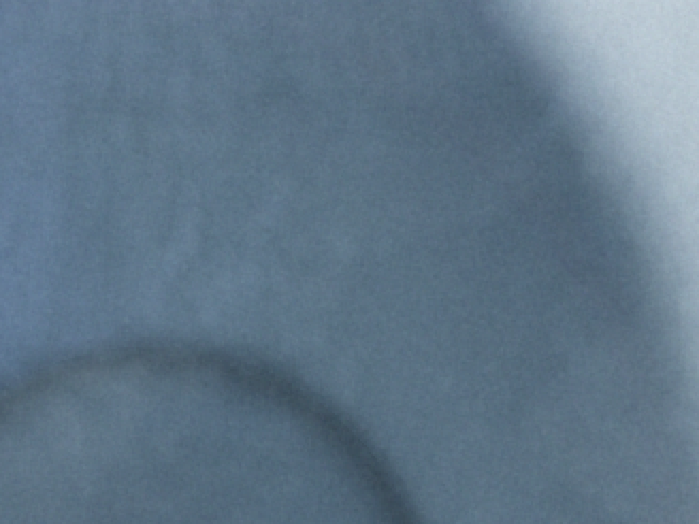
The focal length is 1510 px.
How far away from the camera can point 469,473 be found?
0.400 ft

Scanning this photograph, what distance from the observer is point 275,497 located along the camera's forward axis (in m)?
0.143

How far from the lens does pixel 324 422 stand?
0.476 feet

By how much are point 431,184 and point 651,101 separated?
0.088 feet

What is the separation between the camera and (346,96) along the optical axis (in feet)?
0.318

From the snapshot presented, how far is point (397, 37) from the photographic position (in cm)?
8.8

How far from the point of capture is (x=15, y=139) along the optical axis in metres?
0.107

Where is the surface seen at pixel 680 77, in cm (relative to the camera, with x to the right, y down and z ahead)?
(1.5, -0.8, 7.0)

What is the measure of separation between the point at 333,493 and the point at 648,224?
7.1 cm

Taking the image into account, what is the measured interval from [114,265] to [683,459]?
6.1 cm

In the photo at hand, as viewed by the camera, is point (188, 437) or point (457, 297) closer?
point (457, 297)

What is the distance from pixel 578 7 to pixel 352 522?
7.9 centimetres

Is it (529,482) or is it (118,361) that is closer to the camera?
(529,482)

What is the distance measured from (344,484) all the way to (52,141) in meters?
0.050

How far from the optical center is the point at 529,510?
0.110 metres

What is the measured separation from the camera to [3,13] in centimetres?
9.4

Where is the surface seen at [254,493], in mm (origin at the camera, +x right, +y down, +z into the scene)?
(-9, 22, 143)

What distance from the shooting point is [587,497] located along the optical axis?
3.86 inches

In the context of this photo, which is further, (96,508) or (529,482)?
(96,508)

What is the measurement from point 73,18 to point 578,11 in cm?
3.6

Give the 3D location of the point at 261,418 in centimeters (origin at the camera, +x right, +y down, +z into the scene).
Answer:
(-0.8, 1.5, 14.5)
